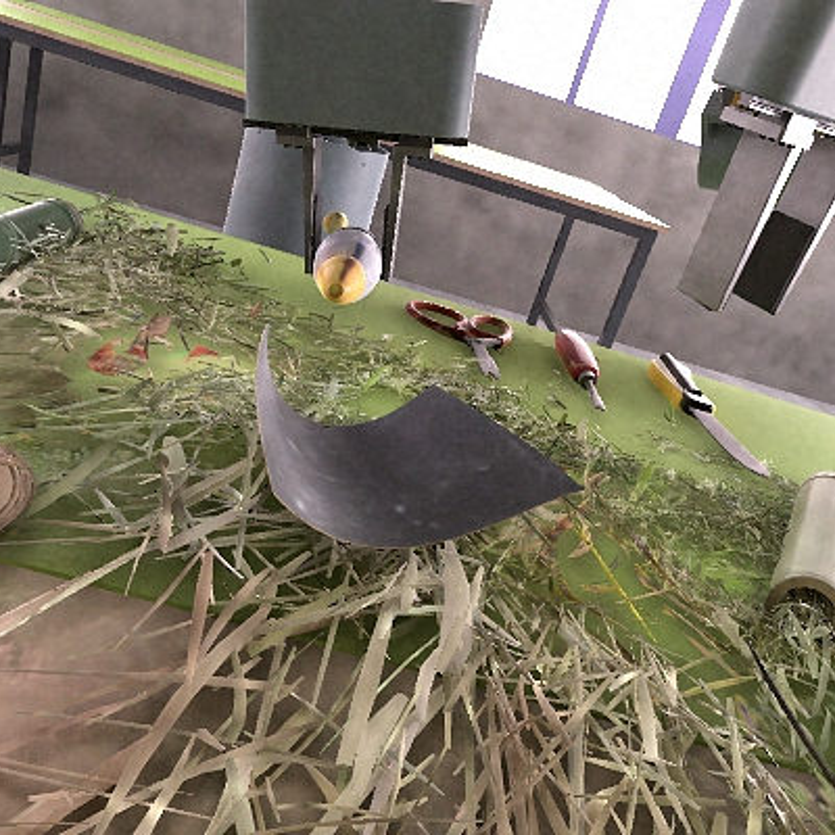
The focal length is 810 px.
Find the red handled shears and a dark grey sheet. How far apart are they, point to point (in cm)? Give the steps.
Red handled shears: pixel (487, 339), depth ≈ 62.9 cm
Dark grey sheet: pixel (426, 468), depth ≈ 34.6 cm
Offset in the image plane ≈ 9.7 cm
Depth offset = 62.9 − 34.6 = 28.3 cm
Distance = √(offset in the image plane² + depth offset²) = √(9.7² + 28.3²) = 29.9 cm
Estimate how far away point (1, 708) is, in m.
0.204
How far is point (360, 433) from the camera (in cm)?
38.4
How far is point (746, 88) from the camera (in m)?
0.363
